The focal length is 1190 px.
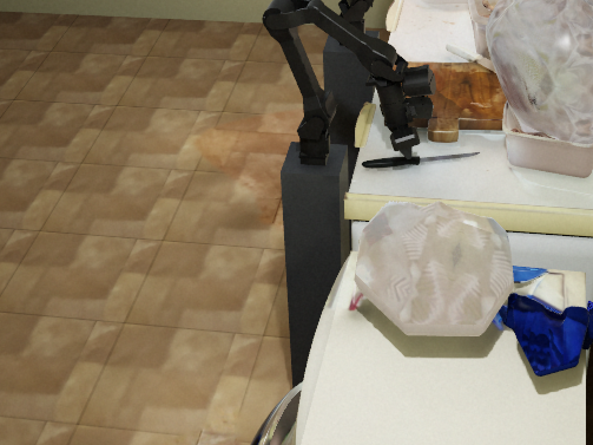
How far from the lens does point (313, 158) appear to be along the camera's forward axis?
9.198 ft

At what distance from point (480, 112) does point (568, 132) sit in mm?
276

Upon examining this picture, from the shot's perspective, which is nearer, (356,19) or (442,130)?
(442,130)

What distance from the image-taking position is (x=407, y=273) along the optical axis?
223.7 cm

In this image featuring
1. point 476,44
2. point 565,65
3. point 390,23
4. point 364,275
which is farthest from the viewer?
point 390,23

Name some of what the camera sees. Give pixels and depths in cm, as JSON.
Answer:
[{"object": "black handled knife", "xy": [384, 164], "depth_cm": 277.8}, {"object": "blue cloth", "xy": [566, 331], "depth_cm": 215.2}, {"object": "white handled large knife", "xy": [469, 58], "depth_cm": 314.0}, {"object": "small plastic tub", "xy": [525, 149], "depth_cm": 272.4}]

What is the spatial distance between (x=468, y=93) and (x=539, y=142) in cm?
35.3

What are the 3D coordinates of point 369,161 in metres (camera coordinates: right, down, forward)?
(0.171, -0.144, 2.783)

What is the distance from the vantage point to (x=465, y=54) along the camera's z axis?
3157mm

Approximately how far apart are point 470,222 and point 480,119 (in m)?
0.603

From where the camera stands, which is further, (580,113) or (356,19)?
(356,19)

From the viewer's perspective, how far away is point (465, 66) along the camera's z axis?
3117 millimetres

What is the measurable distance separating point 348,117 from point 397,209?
1044 mm

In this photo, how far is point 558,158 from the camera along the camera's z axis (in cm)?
270.5

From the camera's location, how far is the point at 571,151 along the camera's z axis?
2678mm

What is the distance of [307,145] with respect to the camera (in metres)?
2.793

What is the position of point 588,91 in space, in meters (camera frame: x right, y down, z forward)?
(0.650, -0.291, 2.640)

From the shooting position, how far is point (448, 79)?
306.6 cm
